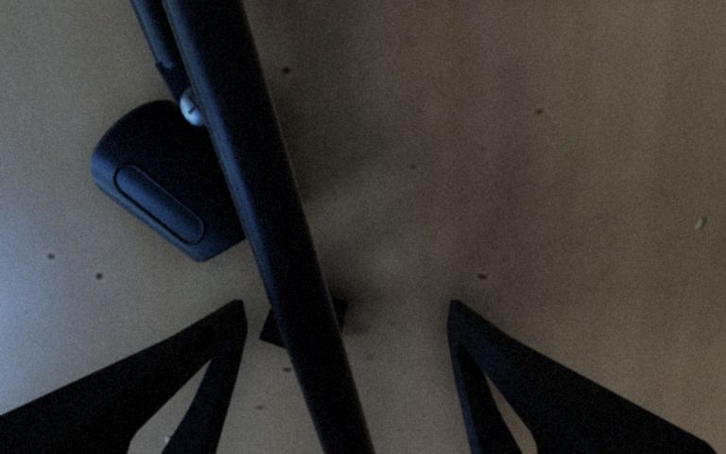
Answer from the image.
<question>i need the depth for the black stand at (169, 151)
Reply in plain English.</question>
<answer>About 9.0 cm from the camera.</answer>
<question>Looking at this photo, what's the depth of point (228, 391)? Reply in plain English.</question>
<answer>Depth: 11.2 cm.</answer>
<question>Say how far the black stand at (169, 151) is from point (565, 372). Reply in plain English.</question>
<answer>Somewhere around 10.5 cm.</answer>
